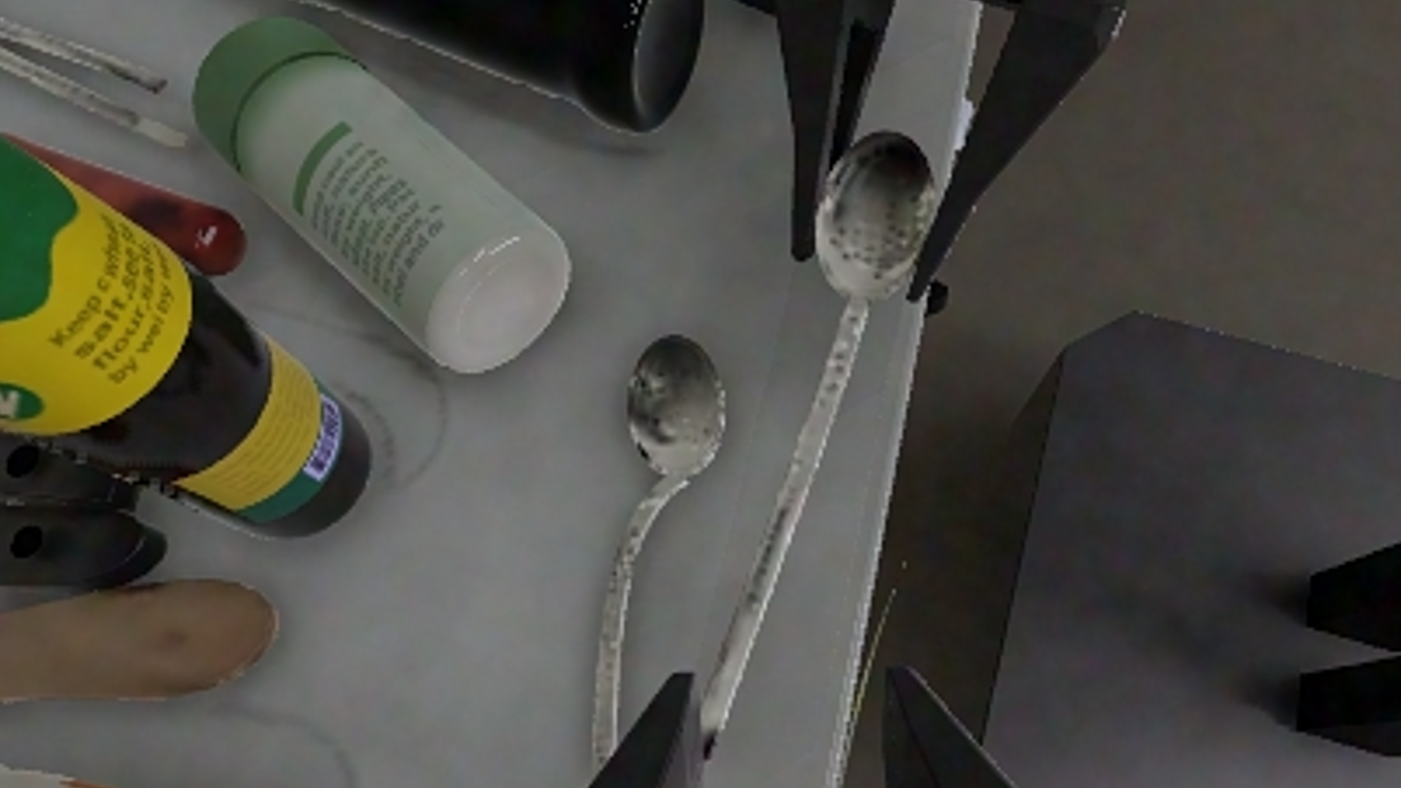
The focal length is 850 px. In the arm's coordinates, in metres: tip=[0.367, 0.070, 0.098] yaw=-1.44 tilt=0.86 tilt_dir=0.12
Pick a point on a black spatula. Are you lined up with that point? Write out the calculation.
Black spatula: pixel (120, 538)
Where the gripper would land if lowered vertically: (782, 741)
Offset right in the image ≈ -0.194 m
Offset up in the image ≈ 0.062 m
Image right, in the arm's axes = (cos(yaw), sin(yaw)) = (cos(-1.44), sin(-1.44)) = (0.130, -0.991)
Image up, in the arm's axes = (-sin(yaw), cos(yaw)) = (0.991, 0.130)
Move = offset right * image right + offset up * image up = -0.194 * (0.130, -0.991) + 0.062 * (0.991, 0.130) = (0.036, 0.200) m
Target = tip + move = (0.367, 0.070) + (0.036, 0.200) = (0.403, 0.270) m
Distance to move = sqrt(0.036^2 + 0.200^2) = 0.203 m
Lined up (within 0.02 m)? 0.203 >= 0.02, so no
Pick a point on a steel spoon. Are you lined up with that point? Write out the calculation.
Steel spoon: pixel (674, 409)
Where the gripper would land if lowered vertically: (782, 741)
Offset right in the image ≈ -0.033 m
Offset up in the image ≈ 0.103 m
Image right, in the arm's axes = (cos(yaw), sin(yaw)) = (cos(-1.44), sin(-1.44)) = (0.130, -0.991)
Image up, in the arm's axes = (-sin(yaw), cos(yaw)) = (0.991, 0.130)
Move = offset right * image right + offset up * image up = -0.033 * (0.130, -0.991) + 0.103 * (0.991, 0.130) = (0.098, 0.046) m
Target = tip + move = (0.367, 0.070) + (0.098, 0.046) = (0.465, 0.116) m
Distance to move = sqrt(0.098^2 + 0.046^2) = 0.108 m
Lined up (within 0.02 m)? 0.108 >= 0.02, so no
